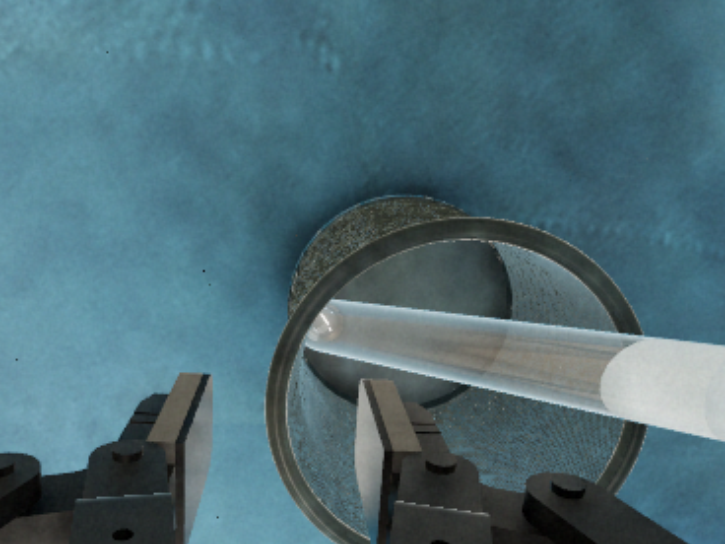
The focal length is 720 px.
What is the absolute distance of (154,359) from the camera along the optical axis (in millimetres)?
261

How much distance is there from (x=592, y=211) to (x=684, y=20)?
6.8cm

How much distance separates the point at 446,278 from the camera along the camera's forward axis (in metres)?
0.263

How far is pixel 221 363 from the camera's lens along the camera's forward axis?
264mm

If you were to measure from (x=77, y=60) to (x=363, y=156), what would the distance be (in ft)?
0.334

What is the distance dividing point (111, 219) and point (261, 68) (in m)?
0.074

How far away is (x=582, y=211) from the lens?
0.265m

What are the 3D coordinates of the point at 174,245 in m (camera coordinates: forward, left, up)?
(0.253, 0.068, 0.009)

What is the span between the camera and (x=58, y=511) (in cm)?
10.2

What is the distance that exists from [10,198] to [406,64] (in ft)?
0.474

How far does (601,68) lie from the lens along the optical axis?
10.05 inches

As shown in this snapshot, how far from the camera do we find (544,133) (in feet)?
0.846

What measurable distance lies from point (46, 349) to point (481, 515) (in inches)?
8.27

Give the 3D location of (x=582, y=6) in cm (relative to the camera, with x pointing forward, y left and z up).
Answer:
(25.0, -7.1, 8.7)

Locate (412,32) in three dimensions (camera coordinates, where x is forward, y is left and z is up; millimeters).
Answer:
(246, -16, 79)

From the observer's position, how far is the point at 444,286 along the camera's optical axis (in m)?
0.264

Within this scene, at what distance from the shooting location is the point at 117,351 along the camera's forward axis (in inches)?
10.19
